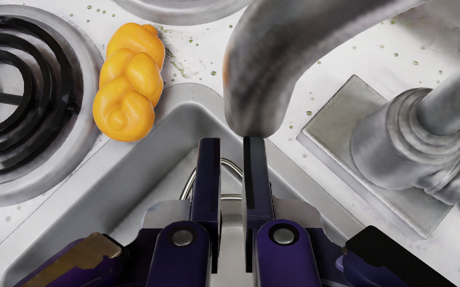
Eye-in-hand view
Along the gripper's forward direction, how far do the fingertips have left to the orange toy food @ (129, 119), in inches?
3.7 inches

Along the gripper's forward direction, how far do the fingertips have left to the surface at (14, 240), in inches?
2.3 inches

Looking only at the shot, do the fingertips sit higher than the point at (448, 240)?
yes

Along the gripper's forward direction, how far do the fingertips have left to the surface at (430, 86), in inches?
5.1 inches

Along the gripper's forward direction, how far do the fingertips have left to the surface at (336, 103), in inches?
4.1 inches

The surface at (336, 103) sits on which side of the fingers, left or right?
right

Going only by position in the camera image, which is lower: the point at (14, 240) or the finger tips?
the point at (14, 240)

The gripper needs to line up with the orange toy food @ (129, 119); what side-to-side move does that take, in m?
left 0.058 meters

